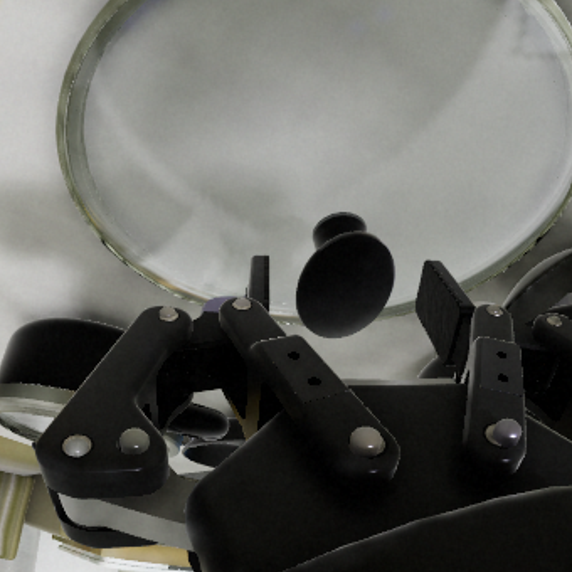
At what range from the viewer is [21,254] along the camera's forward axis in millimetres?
248

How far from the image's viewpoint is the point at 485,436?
78 millimetres

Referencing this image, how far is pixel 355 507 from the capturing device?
7.1 centimetres

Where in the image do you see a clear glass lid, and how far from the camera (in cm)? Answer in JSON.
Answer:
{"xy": [379, 106], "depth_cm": 13.2}

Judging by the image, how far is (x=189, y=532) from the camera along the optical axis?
0.227 feet

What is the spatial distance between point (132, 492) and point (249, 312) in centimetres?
5.7

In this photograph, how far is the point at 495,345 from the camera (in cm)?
10.4

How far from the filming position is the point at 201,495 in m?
0.072

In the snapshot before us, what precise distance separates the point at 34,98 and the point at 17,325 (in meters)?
0.235

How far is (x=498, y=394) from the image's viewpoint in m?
0.088

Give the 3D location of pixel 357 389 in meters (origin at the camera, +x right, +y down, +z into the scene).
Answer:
(0.015, 0.022, 0.099)

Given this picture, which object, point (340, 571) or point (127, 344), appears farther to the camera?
point (127, 344)

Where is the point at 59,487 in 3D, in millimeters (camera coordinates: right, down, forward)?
(-38, 37, 72)

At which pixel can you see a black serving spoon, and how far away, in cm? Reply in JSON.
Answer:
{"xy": [566, 268], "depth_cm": 25.2}

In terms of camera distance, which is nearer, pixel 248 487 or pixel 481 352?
pixel 248 487

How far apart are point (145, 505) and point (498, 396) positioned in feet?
0.228

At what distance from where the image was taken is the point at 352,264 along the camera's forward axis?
14.6cm

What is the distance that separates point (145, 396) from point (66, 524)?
0.107 ft

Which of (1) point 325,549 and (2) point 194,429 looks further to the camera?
(2) point 194,429
